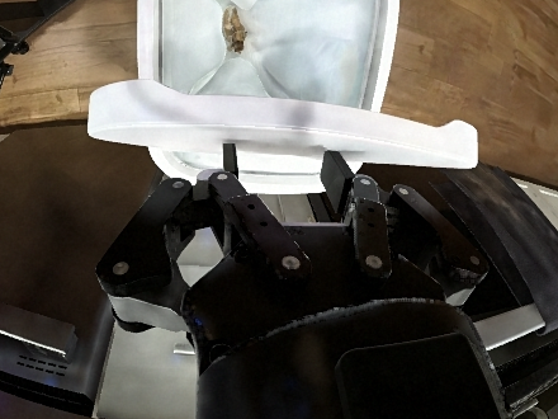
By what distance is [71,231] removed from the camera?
392 millimetres

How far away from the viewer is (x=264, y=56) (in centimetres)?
55.2

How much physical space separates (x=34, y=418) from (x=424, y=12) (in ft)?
4.228

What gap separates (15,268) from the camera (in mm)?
305

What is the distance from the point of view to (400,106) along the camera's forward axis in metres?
0.967

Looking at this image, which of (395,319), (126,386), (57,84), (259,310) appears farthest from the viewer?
(57,84)

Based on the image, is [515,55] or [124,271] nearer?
[124,271]

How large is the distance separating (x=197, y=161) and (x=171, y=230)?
0.344 meters

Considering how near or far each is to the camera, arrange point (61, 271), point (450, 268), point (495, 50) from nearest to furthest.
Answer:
point (450, 268)
point (61, 271)
point (495, 50)

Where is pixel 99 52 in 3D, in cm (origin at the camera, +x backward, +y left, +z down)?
(-71.1, 53.7, -50.2)

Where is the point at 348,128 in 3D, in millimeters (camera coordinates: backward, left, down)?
(-128, -32, -36)

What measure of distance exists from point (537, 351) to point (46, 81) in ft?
4.620

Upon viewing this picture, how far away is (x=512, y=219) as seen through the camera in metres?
0.441

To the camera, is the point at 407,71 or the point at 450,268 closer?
the point at 450,268

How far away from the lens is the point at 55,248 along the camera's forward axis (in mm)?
357

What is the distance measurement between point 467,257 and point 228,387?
9.7cm

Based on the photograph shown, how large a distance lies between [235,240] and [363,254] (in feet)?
0.152

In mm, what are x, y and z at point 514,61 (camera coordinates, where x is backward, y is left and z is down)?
(-877, -1023, -619)

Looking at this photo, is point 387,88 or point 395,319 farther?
point 387,88

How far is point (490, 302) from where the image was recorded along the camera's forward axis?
0.375 metres

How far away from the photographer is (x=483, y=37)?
0.821 m

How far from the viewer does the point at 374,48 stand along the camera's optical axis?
1.098ft

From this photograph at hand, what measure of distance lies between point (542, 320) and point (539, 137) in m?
1.412
